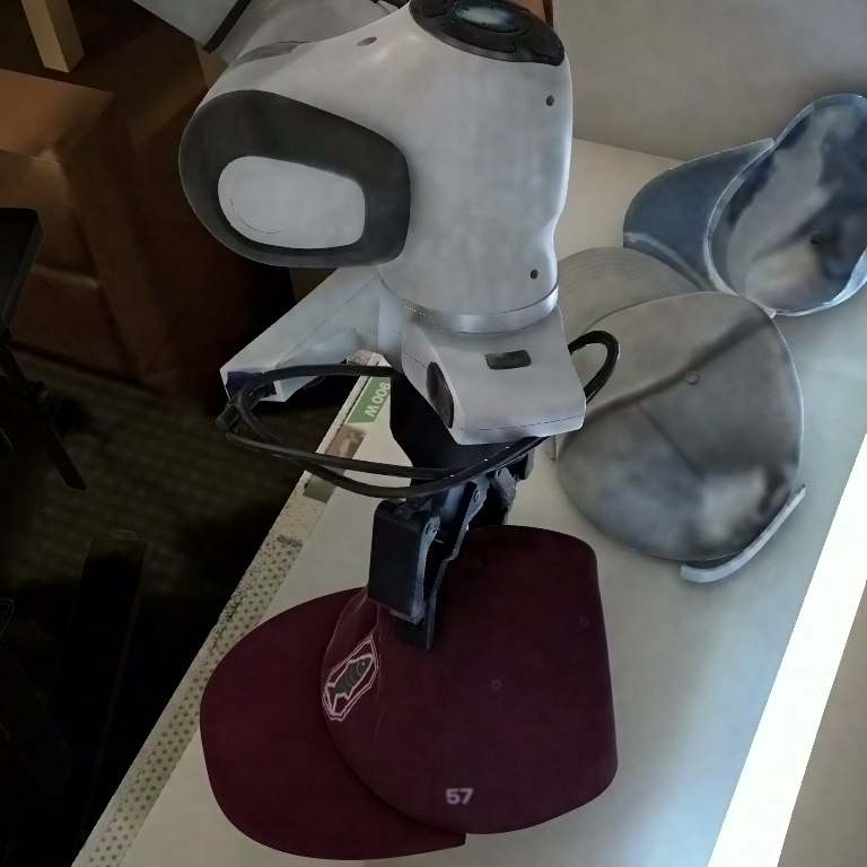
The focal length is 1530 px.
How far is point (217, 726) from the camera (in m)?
0.922
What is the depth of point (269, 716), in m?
0.917
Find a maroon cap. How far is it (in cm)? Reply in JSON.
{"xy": [320, 750], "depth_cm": 89.8}
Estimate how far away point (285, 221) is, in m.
0.691
